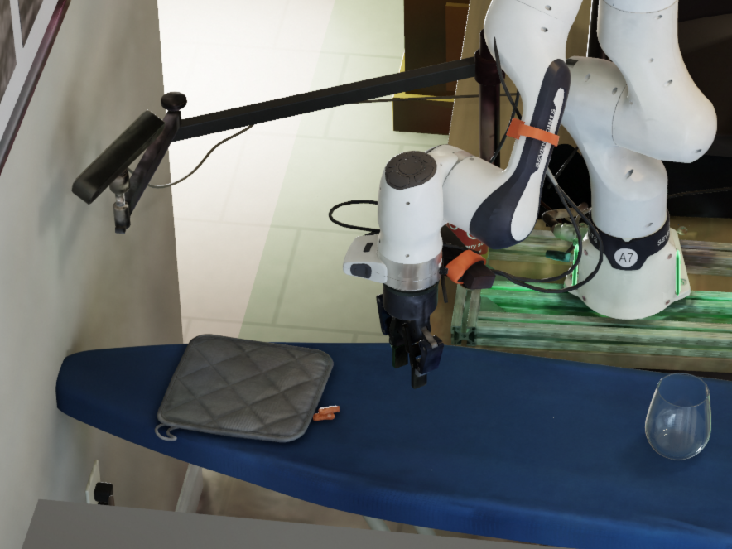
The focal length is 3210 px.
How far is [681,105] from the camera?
4.481 meters

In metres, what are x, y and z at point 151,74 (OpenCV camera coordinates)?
(-0.338, -0.314, 5.055)

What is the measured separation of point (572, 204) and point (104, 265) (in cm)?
85.8

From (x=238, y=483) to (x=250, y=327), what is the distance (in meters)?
0.430

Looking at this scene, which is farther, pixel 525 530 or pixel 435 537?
pixel 525 530

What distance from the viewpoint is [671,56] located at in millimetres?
4472

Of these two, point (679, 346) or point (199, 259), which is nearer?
point (679, 346)

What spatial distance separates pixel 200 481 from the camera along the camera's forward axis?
18.695 ft

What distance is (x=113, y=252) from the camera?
4.882 metres

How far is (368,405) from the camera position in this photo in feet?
14.836

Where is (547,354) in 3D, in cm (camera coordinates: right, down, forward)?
(27.0, 11.9, 476.4)

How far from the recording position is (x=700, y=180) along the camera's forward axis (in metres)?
4.942

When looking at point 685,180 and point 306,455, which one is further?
point 685,180

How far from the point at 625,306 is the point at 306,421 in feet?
1.788

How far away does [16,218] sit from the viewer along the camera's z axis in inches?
167.85

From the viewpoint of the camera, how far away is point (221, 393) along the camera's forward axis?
4.525 m

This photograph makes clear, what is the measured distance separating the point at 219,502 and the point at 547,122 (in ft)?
5.454

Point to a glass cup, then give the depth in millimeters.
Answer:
(665, 423), 4377 millimeters
